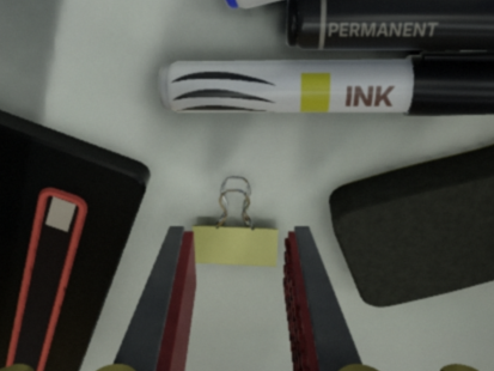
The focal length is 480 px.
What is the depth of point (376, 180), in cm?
19.6
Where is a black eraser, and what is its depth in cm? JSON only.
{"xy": [438, 205], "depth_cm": 18.3}
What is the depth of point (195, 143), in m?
0.197
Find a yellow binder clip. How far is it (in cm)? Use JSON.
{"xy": [229, 248], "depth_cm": 21.4}
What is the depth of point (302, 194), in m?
0.208
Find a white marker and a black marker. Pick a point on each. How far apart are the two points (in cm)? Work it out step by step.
White marker: pixel (302, 77), depth ≈ 16.0 cm
Black marker: pixel (419, 11), depth ≈ 14.5 cm
Difference in the image plane ≈ 3.8 cm
Depth difference = 16.0 - 14.5 = 1.5 cm
Straight-line distance = √(difference in the image plane² + depth difference²) = √(3.8² + 1.5²) = 4.1 cm
